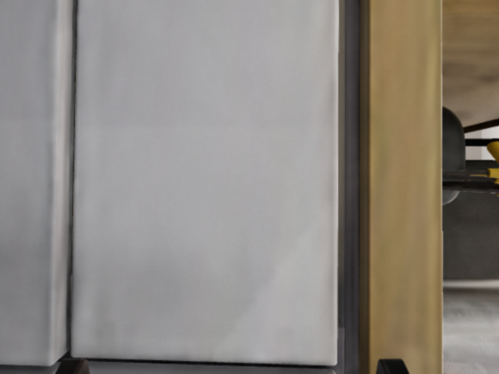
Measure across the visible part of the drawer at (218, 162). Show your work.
Real size: about 13.9 cm
Edges: (74, 161), (338, 163)
Size in pixels = sqrt((338 - 74)^2 + (163 - 161)^2) = 264 px
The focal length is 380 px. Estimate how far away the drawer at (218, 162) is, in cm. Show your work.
Depth = focal length * real size / size in pixels = 380 * 13.9 / 264 = 20.0 cm
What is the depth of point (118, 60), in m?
0.205
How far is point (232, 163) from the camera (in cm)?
20.1
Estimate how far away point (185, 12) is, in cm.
20.4
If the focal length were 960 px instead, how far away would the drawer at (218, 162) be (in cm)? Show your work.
Depth = focal length * real size / size in pixels = 960 * 13.9 / 264 = 50.5 cm
